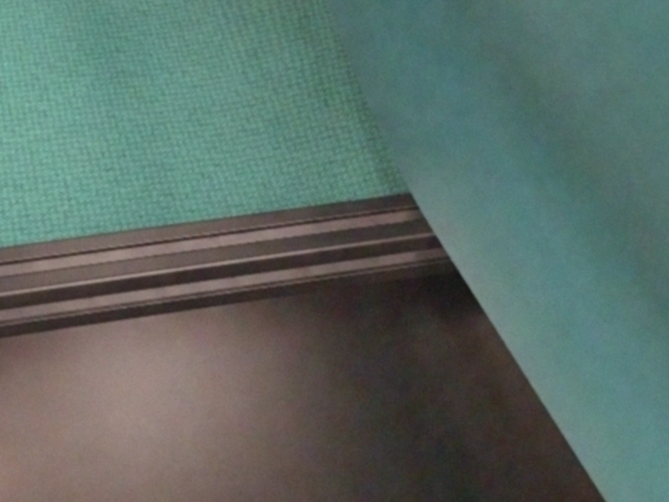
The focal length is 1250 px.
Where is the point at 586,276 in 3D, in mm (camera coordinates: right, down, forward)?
(67, 7, 347)

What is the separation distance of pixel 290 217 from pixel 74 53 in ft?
0.43

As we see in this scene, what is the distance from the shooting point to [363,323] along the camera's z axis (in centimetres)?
38.6

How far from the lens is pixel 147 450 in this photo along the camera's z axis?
345mm

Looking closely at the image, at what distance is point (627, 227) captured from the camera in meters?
0.34

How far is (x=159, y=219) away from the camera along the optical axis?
1.326 feet

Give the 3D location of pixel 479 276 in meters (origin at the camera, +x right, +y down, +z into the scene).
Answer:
(0.042, 0.007, 0.371)

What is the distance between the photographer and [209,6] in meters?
0.49

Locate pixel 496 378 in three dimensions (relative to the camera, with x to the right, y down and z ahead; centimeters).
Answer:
(4.7, 3.7, 37.7)

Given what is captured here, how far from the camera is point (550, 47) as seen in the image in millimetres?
368

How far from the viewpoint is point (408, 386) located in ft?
1.22

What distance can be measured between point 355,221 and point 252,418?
0.08 metres

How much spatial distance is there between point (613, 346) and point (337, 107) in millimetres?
152

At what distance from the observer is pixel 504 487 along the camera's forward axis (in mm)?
351

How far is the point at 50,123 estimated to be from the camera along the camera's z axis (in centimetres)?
43.5
